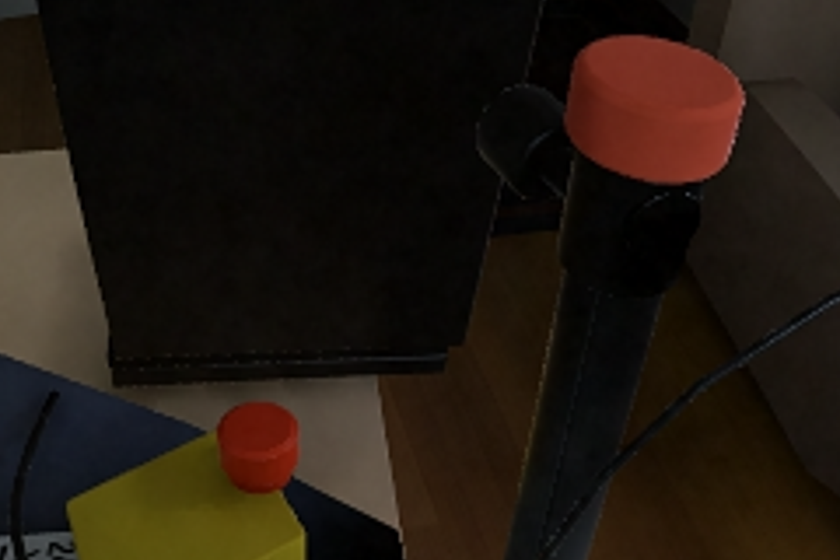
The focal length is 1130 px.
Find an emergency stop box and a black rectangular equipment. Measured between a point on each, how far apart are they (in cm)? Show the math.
Emergency stop box: pixel (204, 519), depth ≈ 52.3 cm
Black rectangular equipment: pixel (215, 369), depth ≈ 85.1 cm
Gap across the image ≈ 10.9 cm
Depth gap = 85.1 − 52.3 = 32.8 cm
Total distance = √(gap across the image² + depth gap²) = √(10.9² + 32.8²) = 34.6 cm
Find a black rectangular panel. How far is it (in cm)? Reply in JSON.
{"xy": [250, 145], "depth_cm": 63.6}
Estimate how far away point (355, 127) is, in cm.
63.4
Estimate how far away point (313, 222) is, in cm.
70.6
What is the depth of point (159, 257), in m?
0.718
